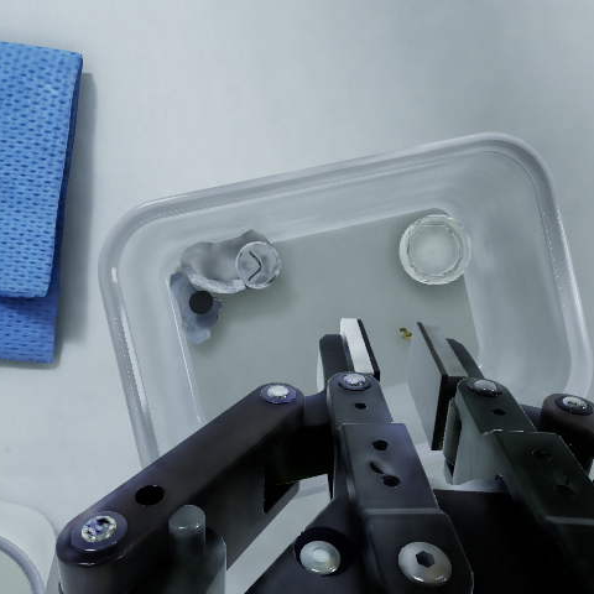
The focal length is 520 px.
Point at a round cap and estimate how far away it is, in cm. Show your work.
Location: (433, 259)
Endpoints: (399, 249), (471, 249)
Size in the image = 471 - 399 = 72 px
Actual size ≈ 3.3 cm
Distance from the camera = focal length · actual size / size in the image = 520 · 3.3 / 72 = 23.8 cm
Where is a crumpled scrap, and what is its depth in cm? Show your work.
Location: (256, 258)
Endpoints: (186, 274), (278, 255)
Size in the image = √((278 - 186)² + (274 - 255)²) = 94 px
Actual size ≈ 4.0 cm
Distance from the camera = focal length · actual size / size in the image = 520 · 4.0 / 94 = 22.1 cm
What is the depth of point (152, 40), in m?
0.23
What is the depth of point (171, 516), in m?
0.08
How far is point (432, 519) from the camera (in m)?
0.07
